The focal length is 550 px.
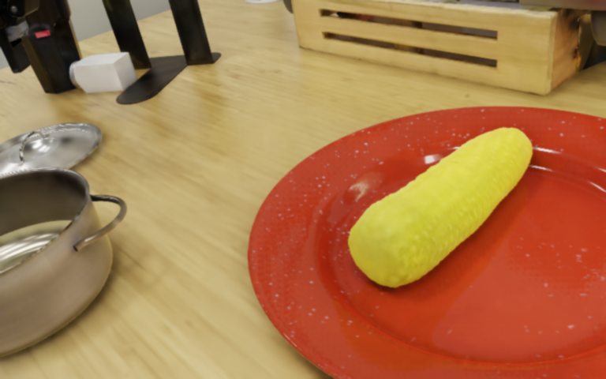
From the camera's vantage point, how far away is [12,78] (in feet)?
2.443

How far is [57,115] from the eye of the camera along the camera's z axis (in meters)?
0.598

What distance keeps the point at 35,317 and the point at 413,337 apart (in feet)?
0.634

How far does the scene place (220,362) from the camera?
0.887ft

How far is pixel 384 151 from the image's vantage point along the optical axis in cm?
38.4

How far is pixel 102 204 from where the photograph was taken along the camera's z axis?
0.421 metres

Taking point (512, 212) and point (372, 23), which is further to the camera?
point (372, 23)

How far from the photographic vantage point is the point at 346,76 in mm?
556

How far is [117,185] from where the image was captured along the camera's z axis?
17.35 inches

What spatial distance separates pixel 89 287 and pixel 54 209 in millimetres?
90

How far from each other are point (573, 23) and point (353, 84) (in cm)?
19.4

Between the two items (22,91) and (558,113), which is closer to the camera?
(558,113)

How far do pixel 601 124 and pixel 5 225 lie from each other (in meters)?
0.398

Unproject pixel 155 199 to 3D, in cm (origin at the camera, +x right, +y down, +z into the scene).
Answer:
(-11.1, 0.7, 41.3)

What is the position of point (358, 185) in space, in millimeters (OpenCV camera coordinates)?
(37, -3, 365)

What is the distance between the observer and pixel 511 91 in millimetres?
466

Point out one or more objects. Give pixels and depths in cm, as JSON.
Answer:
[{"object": "yellow corn", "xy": [434, 221], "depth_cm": 27.4}, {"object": "white salt shaker", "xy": [121, 65], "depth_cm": 62.3}, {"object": "black stand", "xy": [192, 21], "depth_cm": 63.3}]

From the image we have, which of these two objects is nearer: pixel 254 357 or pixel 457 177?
pixel 254 357
